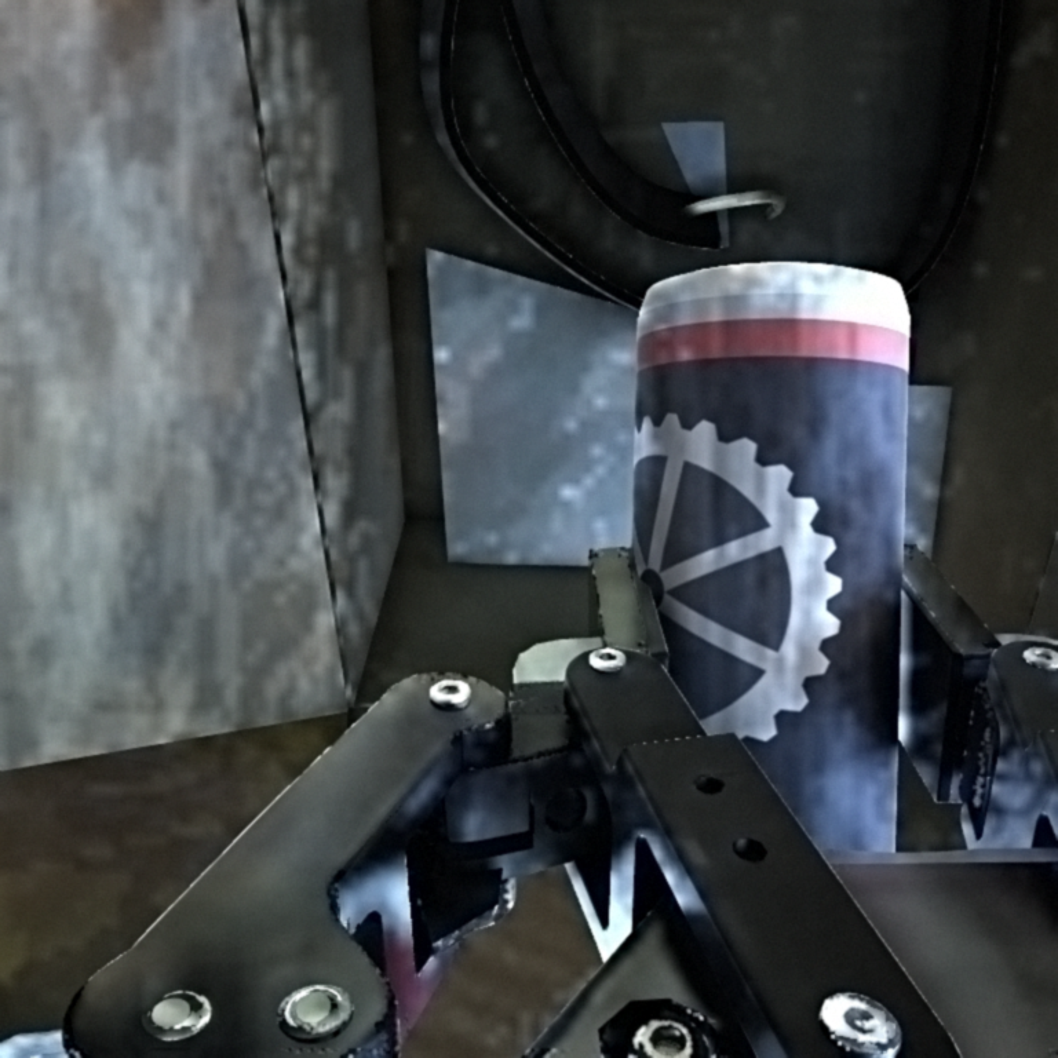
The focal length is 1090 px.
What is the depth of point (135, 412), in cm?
28.2
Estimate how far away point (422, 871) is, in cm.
12.1
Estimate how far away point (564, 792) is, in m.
0.127
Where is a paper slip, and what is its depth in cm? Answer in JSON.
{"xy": [706, 172], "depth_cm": 39.4}
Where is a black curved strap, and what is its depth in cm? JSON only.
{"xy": [612, 185], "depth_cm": 37.6}
